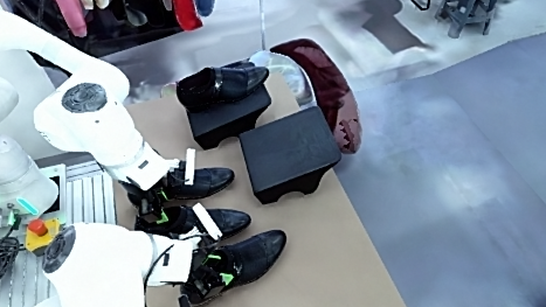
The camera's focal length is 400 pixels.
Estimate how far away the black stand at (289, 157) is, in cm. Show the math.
Physical span ≈ 25.2 cm
Edge pixels: (247, 174), (335, 140)
Apparent span = √((335 - 247)² + (174 - 140)²) = 94 px
Depth = focal length × physical span / apparent span = 400 × 25.2 / 94 = 107.2 cm
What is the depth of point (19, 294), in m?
1.05
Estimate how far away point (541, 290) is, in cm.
187.8
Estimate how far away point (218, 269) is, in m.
0.94
